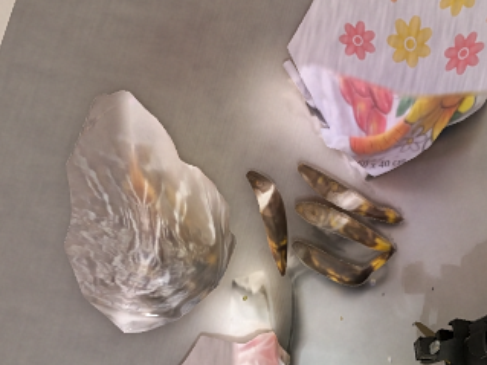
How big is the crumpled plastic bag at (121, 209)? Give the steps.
Actual span ≈ 29.2 cm
Edge pixels: (71, 152), (201, 300)
Span in pixels = sqrt((201 - 71)^2 + (300 - 152)^2) = 197 px
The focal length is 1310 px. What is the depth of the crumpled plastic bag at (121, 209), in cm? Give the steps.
Depth = focal length * actual span / span in pixels = 1310 * 29.2 / 197 = 194.2 cm
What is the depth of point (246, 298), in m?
1.93
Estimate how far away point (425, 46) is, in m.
2.02
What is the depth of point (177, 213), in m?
1.92
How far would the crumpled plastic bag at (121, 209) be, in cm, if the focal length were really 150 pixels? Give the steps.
Depth = focal length * actual span / span in pixels = 150 * 29.2 / 197 = 22.2 cm
